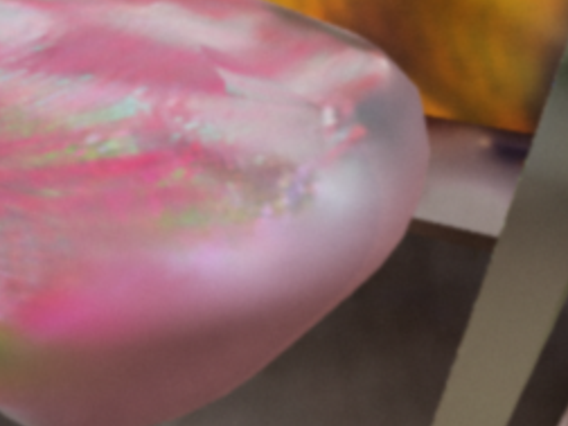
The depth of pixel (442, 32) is 0.630m.
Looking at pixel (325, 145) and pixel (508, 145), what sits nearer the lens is pixel (325, 145).
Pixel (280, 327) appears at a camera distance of 0.616m.
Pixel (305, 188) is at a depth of 0.500m.
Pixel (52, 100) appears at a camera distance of 0.500m.
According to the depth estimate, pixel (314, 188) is 0.499m from the camera.
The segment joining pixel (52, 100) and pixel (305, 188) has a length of 0.115m.
